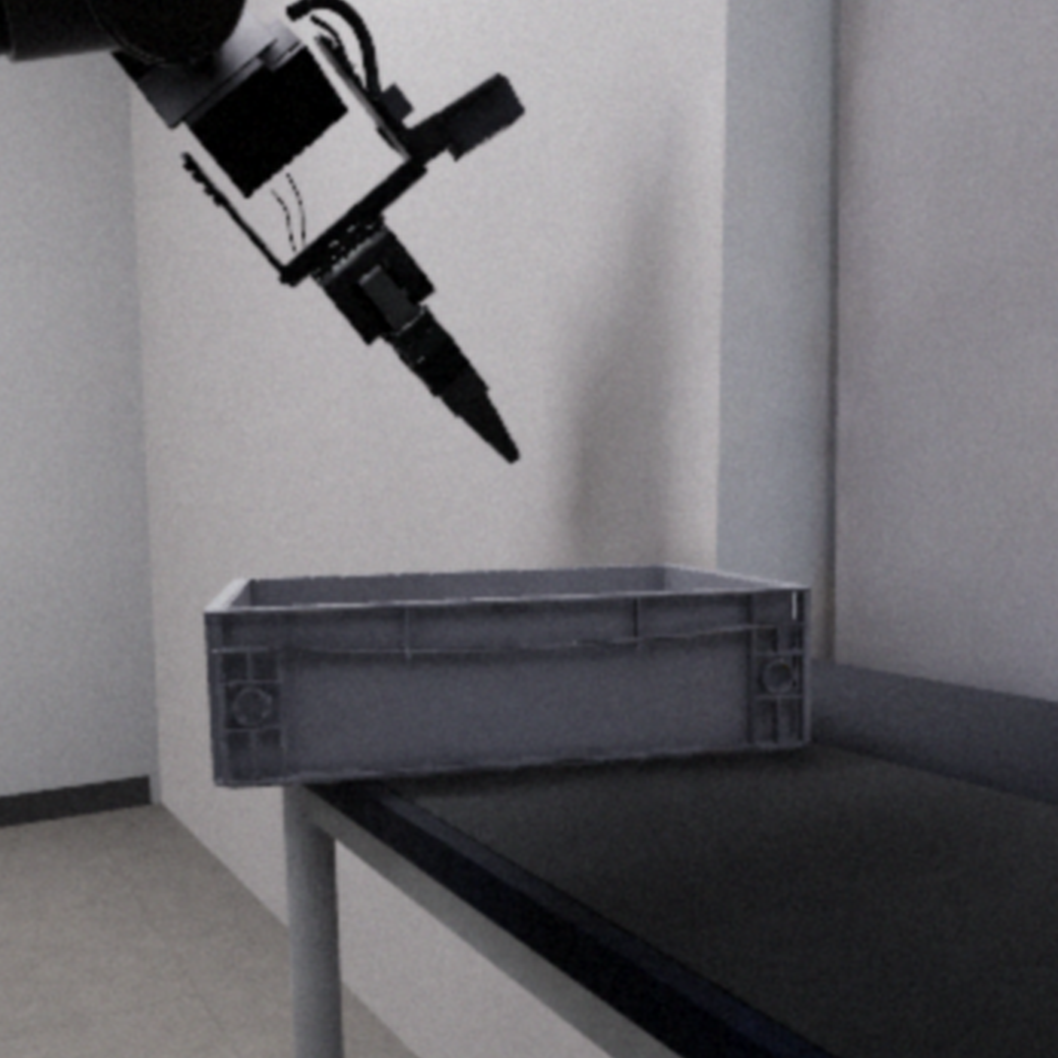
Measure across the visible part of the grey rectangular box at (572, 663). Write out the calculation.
True size ≈ 38.9 cm
Opposite edges: (207, 685), (810, 650)
Apparent size = √((810 − 207)² + (685 − 650)²) = 604 px
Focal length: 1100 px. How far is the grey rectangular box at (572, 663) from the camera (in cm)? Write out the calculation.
Depth = focal length × true size / apparent size = 1100 × 38.9 / 604 = 70.8 cm
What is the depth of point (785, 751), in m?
0.746
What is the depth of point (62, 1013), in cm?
201.6
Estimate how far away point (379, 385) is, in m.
1.804
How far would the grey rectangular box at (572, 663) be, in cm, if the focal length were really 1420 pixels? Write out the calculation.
Depth = focal length × true size / apparent size = 1420 × 38.9 / 604 = 91.5 cm
